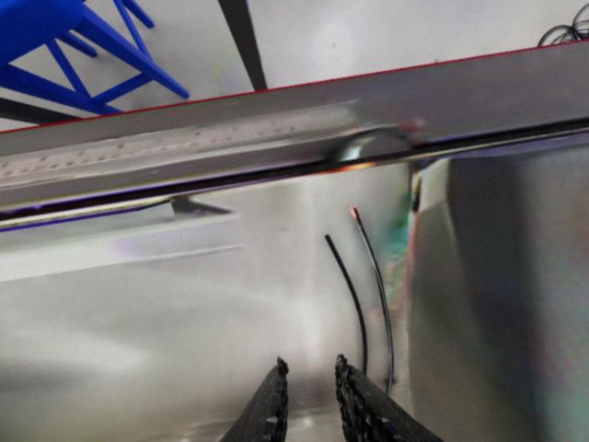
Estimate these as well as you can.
### The cable seen at <381, 286> — how much sideways and how much up or down to line up?
1: 0.054 m to the right, 0.010 m up
2: 0.054 m to the left, 0.010 m up
1

### What left-right and up-down translation of the end effector aligns it with the spot at <505, 326>, leaving depth alone?
1: 0.078 m to the right, 0.016 m up
2: 0.078 m to the left, 0.016 m up
1

### Question for the scene: gripper goes 0.03 m ahead in its facing direction — is the cable seen at <381, 286> still beyond it?
1: Yes
2: No
1

### Compute the depth of the spot at <505, 326> in camera coordinates.
1: 0.075 m
2: 0.048 m
1

### Depth to the spot at <29, 199>, please.
1: 0.106 m
2: 0.063 m
1

